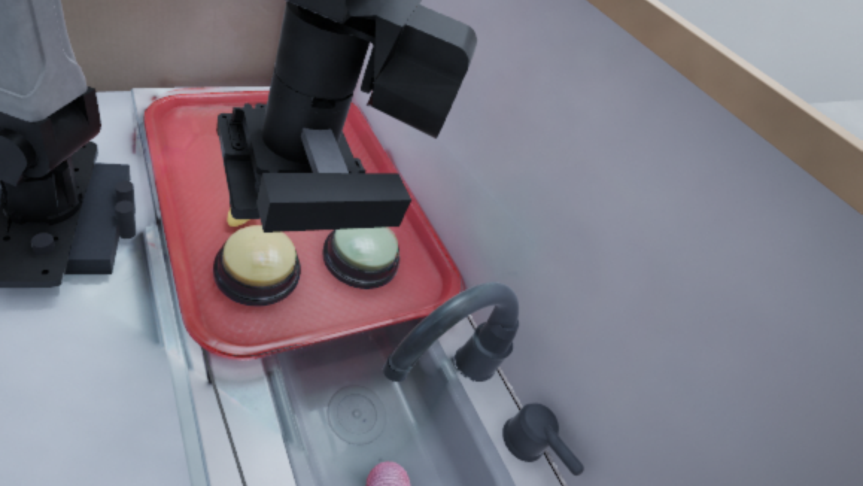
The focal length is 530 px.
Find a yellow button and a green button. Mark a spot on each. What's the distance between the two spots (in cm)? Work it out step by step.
Yellow button: pixel (251, 260), depth: about 52.7 cm
Green button: pixel (376, 264), depth: about 57.2 cm
Gap across the image: about 12.3 cm
Depth gap = 57.2 - 52.7 = 4.5 cm
Distance = sqrt(gap across the image^2 + depth gap^2) = sqrt(12.3^2 + 4.5^2) = 13.1 cm
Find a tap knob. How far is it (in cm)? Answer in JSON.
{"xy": [543, 424], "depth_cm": 47.9}
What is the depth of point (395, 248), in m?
0.595
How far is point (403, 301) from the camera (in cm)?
58.5
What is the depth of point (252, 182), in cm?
38.6
